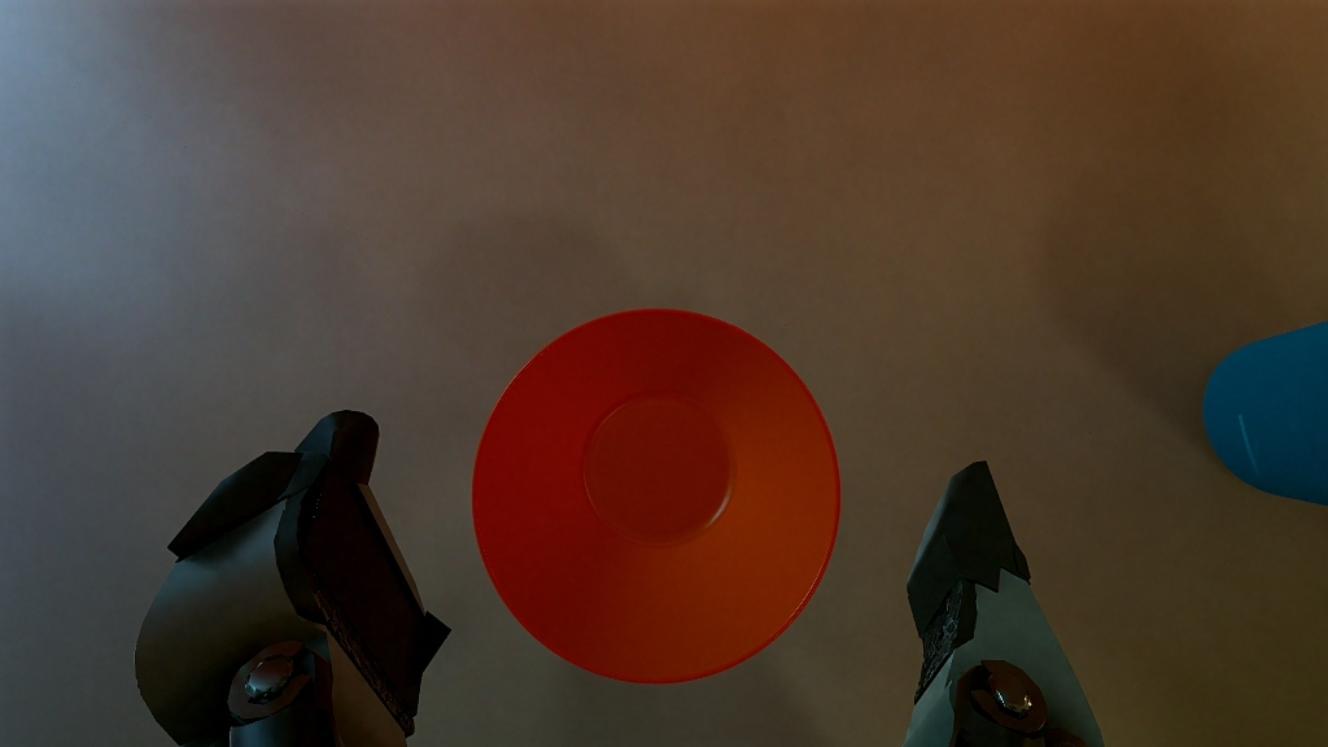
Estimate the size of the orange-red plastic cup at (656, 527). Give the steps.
Actual size: about 8.2 cm
Endpoints: (656, 308), (656, 683)
Size in the image = 683 - 308 = 375 px
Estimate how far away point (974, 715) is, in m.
0.070
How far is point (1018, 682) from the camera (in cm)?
7.2
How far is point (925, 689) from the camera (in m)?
0.093
